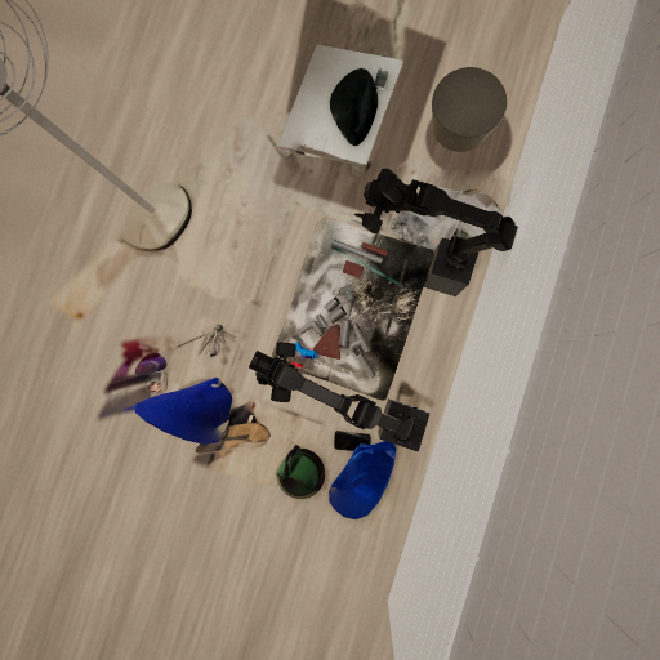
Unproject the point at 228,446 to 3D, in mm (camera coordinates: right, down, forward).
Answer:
(-410, 473, 1911)

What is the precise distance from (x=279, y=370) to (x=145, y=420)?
93.0cm

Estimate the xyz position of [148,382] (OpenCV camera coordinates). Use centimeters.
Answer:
(-76.1, 22.0, 198.1)

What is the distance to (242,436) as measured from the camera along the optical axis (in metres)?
1.90

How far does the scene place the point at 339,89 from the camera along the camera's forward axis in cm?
177.1

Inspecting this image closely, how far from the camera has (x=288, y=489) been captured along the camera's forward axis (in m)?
1.87

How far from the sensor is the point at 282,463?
1.88 meters

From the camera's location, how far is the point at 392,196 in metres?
1.27

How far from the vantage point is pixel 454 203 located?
1262 millimetres

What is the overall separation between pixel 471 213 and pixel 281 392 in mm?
761

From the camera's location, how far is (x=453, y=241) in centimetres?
156.5

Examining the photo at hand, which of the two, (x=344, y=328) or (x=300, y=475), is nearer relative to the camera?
(x=344, y=328)

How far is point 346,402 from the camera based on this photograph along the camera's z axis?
1.26 m

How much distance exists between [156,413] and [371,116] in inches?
56.13

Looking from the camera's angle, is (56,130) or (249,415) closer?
(56,130)

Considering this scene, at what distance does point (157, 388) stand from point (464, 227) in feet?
4.65

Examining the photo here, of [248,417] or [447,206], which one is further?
[248,417]
